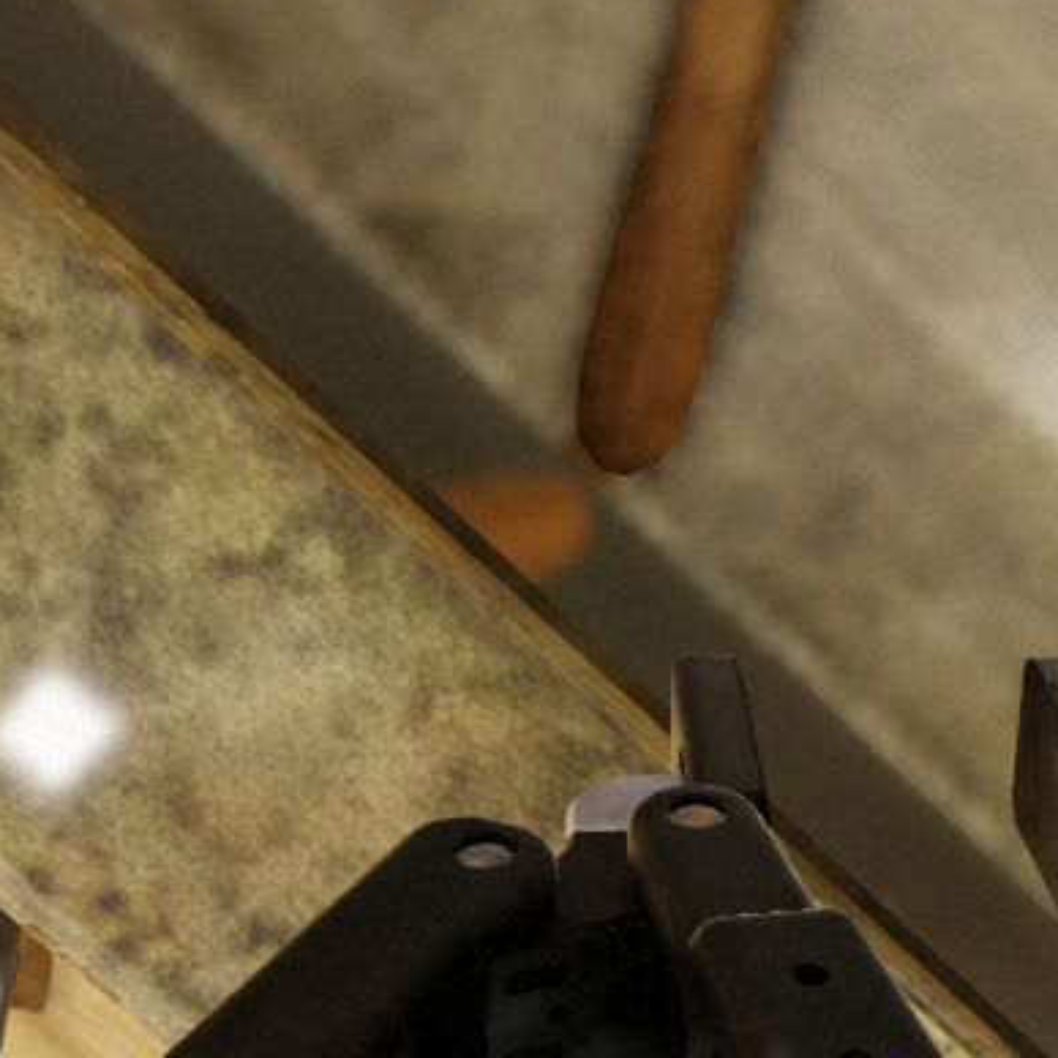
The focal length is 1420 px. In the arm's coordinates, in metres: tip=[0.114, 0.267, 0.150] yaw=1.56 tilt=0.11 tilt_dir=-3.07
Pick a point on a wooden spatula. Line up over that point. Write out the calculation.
Wooden spatula: pixel (625, 404)
Spot straight below the gripper: (744, 476)
Offset right in the picture ~ -0.030 m
Offset up in the picture ~ 0.019 m
Picture right, in the arm's axes = (cos(yaw), sin(yaw)) = (cos(1.56), sin(1.56)) = (0.011, 1.000)
Picture up, in the arm's axes = (-sin(yaw), cos(yaw)) = (-1.000, 0.011)
Move = offset right * picture right + offset up * picture up = -0.030 * (0.011, 1.000) + 0.019 * (-1.000, 0.011) = (-0.019, -0.030) m
Goal = tip + move = (0.114, 0.267) + (-0.019, -0.030) = (0.095, 0.237) m
Distance to move = sqrt((-0.019)**2 + (-0.030)**2) = 0.036 m
Lined up before the move (within 0.02 m)? 0.036 >= 0.02, so no
